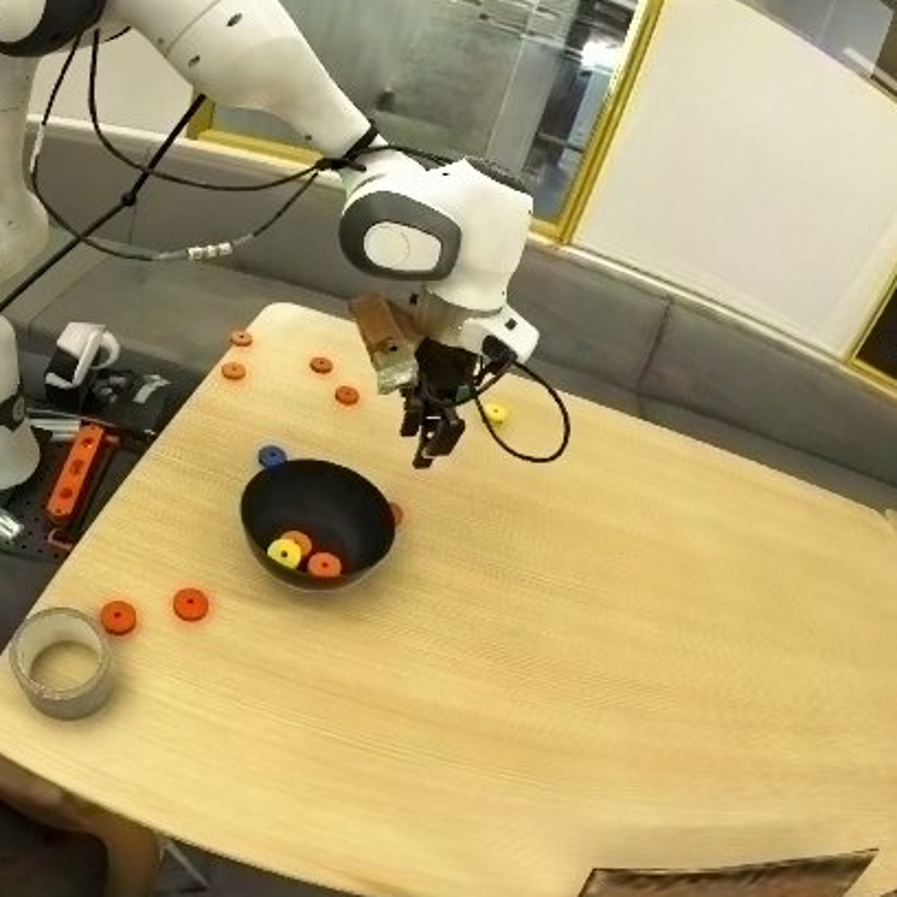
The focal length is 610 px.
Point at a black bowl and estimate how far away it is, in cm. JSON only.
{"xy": [343, 520], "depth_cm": 72.1}
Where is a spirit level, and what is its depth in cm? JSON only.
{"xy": [84, 446], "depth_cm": 86.0}
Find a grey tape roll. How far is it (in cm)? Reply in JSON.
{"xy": [49, 705], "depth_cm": 41.9}
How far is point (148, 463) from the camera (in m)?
0.719
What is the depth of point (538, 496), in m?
0.869
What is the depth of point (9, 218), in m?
0.570
